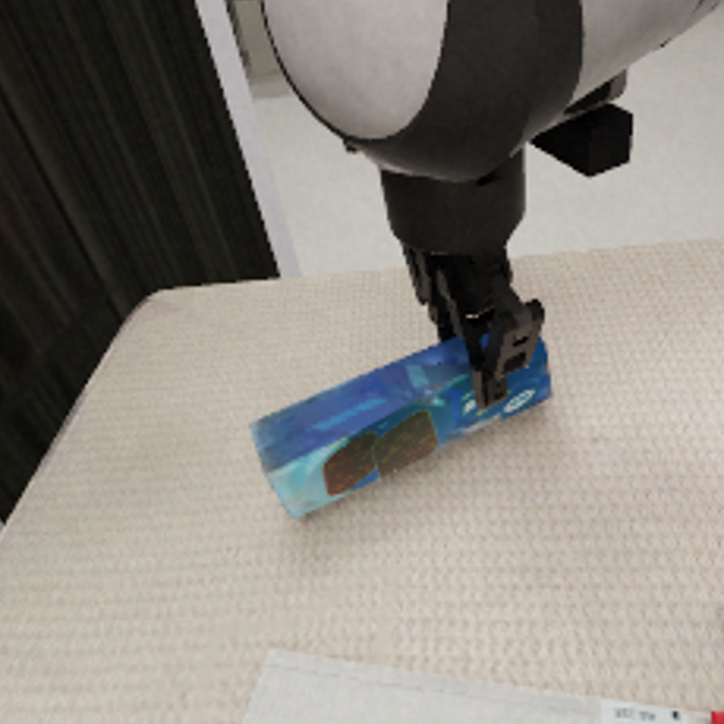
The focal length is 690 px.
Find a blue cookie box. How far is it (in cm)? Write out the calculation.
Position in the image: (303, 448)
Edges: (384, 365), (427, 455)
Apparent size = √((427 - 384)² + (455 - 365)²) = 100 px
Real size ≈ 6.5 cm
Distance from the camera = focal length · real size / apparent size = 690 · 6.5 / 100 = 44.9 cm
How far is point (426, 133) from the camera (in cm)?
17.8
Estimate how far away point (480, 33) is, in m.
0.155
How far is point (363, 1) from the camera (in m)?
0.159
